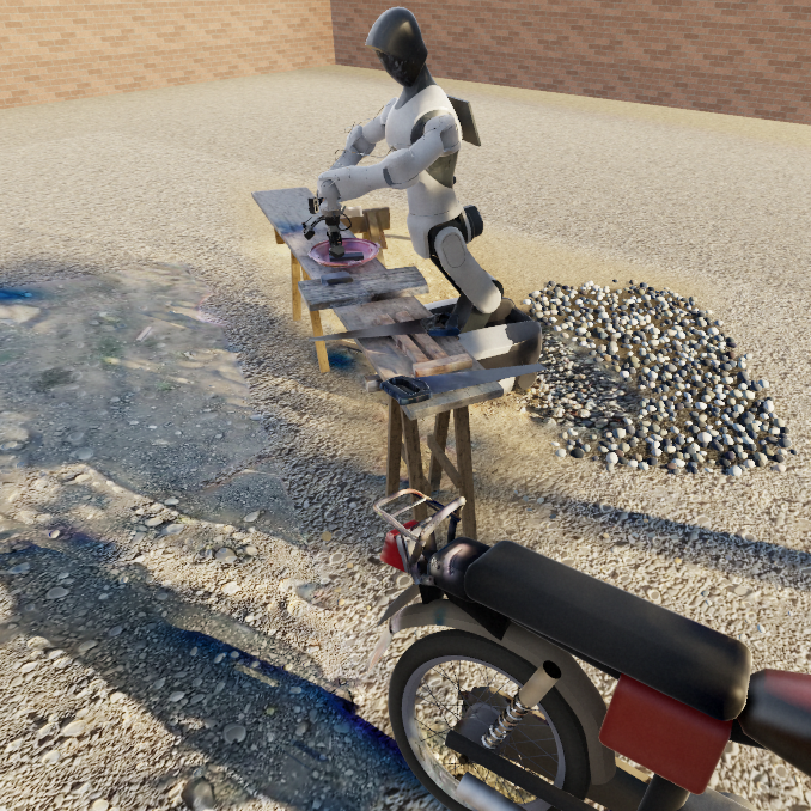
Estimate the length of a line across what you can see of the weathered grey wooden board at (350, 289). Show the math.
Actual span ≈ 49.0 cm
Edge pixels: (302, 296), (425, 279)
Span in the image = √((425 - 302)² + (296 - 279)²) = 124 px
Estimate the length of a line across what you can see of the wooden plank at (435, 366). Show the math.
Actual span ≈ 19.8 cm
Edge pixels: (412, 371), (472, 359)
Span in the image = √((472 - 412)² + (371 - 359)²) = 61 px
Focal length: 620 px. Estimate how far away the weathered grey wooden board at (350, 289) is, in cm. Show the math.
Depth = focal length × actual span / span in the image = 620 × 49.0 / 124 = 245.0 cm
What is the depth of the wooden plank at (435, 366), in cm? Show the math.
Depth = focal length × actual span / span in the image = 620 × 19.8 / 61 = 201.2 cm
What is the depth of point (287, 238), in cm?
292.5
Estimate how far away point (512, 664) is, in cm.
147.5
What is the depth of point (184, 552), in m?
2.401
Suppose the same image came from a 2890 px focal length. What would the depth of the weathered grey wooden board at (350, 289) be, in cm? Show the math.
Depth = focal length × actual span / span in the image = 2890 × 49.0 / 124 = 1142.0 cm
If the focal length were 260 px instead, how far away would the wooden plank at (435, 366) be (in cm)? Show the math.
Depth = focal length × actual span / span in the image = 260 × 19.8 / 61 = 84.4 cm
